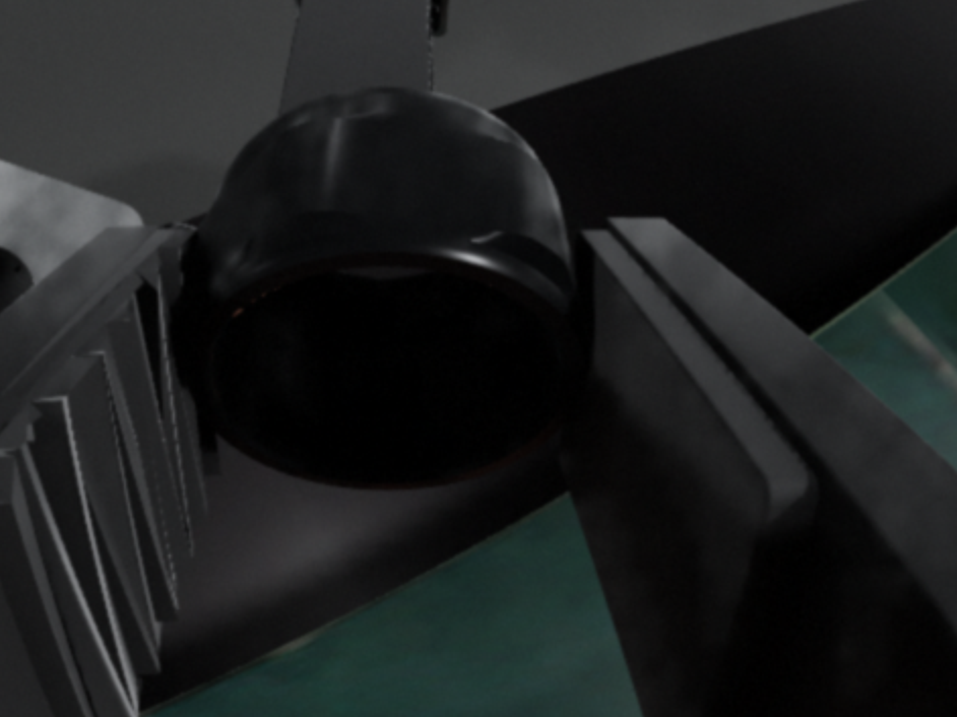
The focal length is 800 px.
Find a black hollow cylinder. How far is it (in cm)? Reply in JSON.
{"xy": [261, 346], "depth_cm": 8.9}
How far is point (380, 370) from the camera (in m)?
0.097
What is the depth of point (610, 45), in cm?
178.9
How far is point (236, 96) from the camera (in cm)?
161.9
